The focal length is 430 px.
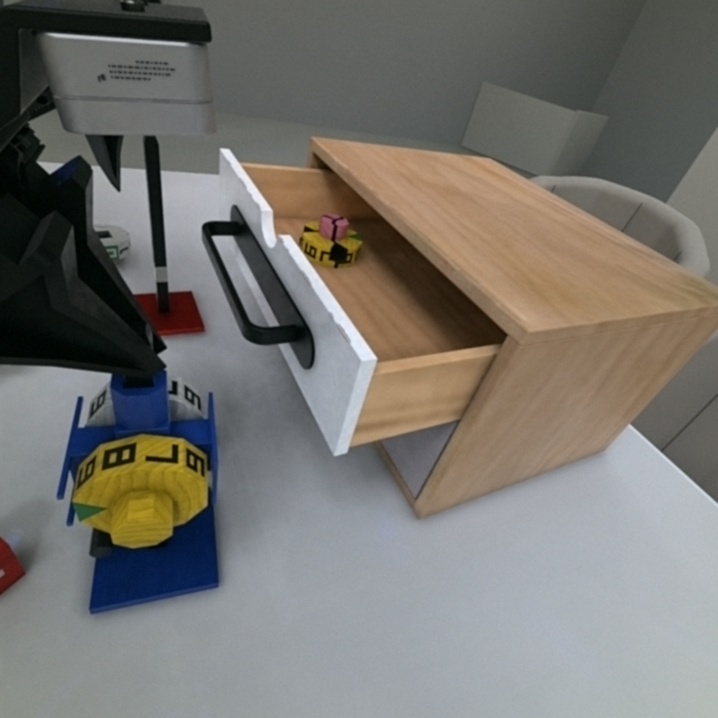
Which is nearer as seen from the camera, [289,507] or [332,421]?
[332,421]

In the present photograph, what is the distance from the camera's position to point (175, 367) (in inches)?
17.48

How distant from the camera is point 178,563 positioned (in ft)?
0.965

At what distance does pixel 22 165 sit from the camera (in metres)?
0.140

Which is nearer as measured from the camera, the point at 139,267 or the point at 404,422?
the point at 404,422

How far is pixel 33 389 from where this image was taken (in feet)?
1.265

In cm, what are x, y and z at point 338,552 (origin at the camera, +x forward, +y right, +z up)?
(33.4, -1.6, -15.0)

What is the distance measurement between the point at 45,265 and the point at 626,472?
543 millimetres

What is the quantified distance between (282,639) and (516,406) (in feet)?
0.726

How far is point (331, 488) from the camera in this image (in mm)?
376

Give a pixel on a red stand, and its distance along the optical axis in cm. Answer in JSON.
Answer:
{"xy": [162, 313], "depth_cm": 49.2}

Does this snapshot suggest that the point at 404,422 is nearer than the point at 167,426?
No

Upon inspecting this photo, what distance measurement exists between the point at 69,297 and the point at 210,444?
4.70 inches

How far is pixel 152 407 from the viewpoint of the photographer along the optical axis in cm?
20.5

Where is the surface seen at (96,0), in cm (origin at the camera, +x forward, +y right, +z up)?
(12.5, -7.6, 10.4)

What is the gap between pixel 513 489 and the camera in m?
0.420

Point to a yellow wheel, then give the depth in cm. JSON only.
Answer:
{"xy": [145, 470], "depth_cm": 20.0}

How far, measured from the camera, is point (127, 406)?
19.9cm

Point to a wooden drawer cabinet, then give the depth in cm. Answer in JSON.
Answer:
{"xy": [443, 335], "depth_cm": 37.2}
